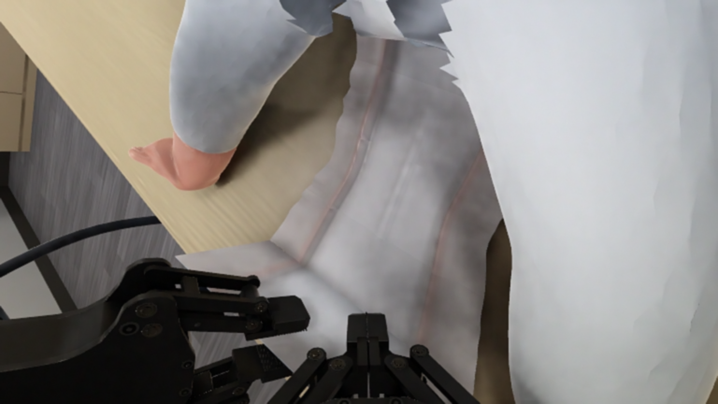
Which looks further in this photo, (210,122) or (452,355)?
(210,122)

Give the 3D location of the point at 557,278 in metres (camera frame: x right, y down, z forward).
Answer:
(0.050, 0.019, 0.092)

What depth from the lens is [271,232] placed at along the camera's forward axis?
0.855ft

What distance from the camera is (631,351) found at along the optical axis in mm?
87

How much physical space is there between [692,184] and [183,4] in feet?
1.112

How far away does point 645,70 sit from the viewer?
0.066 metres

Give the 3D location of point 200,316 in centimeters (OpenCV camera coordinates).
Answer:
(-6.4, 4.6, 14.6)

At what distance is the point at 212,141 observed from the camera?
22.8 centimetres

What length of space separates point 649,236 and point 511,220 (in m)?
0.032

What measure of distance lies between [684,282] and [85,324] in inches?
7.27

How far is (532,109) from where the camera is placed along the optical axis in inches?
3.12

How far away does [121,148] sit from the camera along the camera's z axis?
37.4 cm

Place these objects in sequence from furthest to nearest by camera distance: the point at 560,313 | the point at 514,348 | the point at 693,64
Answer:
the point at 514,348 > the point at 560,313 > the point at 693,64

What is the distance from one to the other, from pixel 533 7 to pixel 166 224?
34.9 cm

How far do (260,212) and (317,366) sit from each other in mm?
153

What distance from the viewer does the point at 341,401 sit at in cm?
11.5

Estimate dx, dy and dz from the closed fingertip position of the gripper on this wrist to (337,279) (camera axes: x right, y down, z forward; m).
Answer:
(-0.016, -0.006, 0.053)

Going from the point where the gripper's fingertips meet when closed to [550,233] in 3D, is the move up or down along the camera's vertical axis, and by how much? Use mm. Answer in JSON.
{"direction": "up", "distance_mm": 46}

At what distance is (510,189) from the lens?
9.6 centimetres

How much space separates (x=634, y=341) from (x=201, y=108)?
207 millimetres

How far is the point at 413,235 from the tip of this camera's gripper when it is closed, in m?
0.049

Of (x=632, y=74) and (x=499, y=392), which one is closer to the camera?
(x=632, y=74)

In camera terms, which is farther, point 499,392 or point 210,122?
point 210,122

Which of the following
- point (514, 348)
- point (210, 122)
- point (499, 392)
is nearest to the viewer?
point (514, 348)

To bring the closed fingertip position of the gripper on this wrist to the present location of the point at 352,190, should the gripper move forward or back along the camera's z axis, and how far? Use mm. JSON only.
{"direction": "forward", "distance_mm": 41}

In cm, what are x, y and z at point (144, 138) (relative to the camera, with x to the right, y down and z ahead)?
(-20.5, -6.0, 34.6)

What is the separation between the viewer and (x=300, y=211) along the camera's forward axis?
23.7 cm
